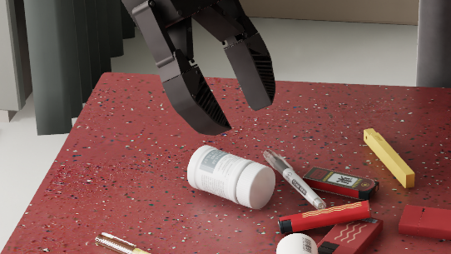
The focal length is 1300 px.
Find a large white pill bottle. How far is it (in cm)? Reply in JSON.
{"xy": [215, 162], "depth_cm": 116.8}
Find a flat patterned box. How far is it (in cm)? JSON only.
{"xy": [365, 191], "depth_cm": 116.8}
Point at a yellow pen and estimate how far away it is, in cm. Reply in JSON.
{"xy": [126, 251], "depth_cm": 110.3}
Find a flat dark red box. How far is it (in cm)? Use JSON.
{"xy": [344, 234], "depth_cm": 110.5}
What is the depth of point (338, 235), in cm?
110.5
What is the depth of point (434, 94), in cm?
135.2
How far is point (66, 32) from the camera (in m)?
2.422
